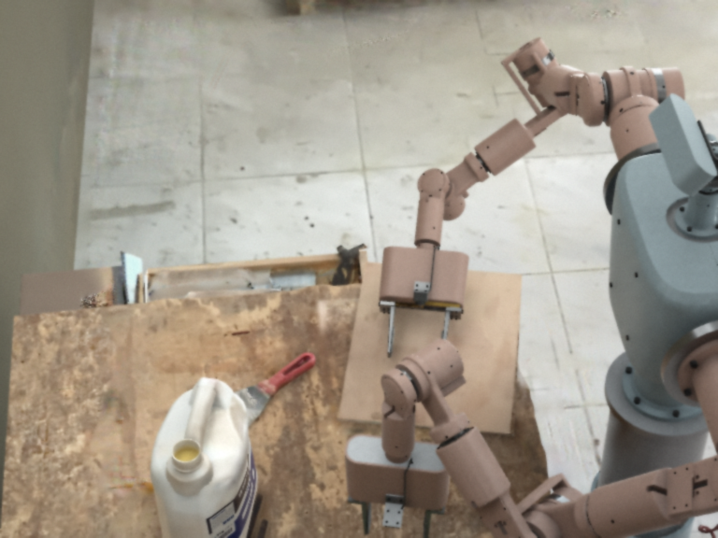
What is the distance between the camera and the red handled scraper @ 251,400 (m)?
2.63 m
point 53,348 further than 4 m from cam
no
Depth estimate for the white jug @ 201,488, please. I need it in m.
2.23 m
delta depth point 502,132 vs point 173,417 (m)?
0.46 m
